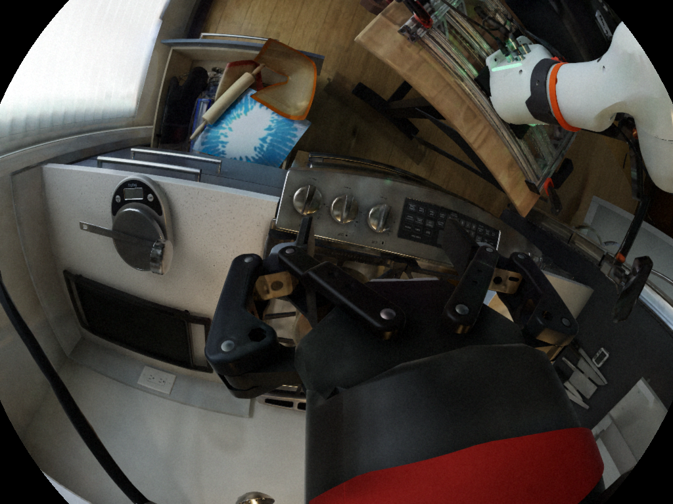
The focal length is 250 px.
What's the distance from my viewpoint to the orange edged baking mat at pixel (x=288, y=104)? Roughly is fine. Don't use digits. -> Eighty-seven centimetres.
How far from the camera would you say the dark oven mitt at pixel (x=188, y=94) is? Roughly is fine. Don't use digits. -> Seventy-eight centimetres.
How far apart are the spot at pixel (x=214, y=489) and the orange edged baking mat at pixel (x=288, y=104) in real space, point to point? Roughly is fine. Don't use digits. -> One hundred thirty centimetres.
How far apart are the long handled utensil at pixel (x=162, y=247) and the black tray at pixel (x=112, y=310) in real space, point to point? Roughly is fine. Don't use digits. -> Thirty-nine centimetres.
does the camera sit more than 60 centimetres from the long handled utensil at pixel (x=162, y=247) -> No.
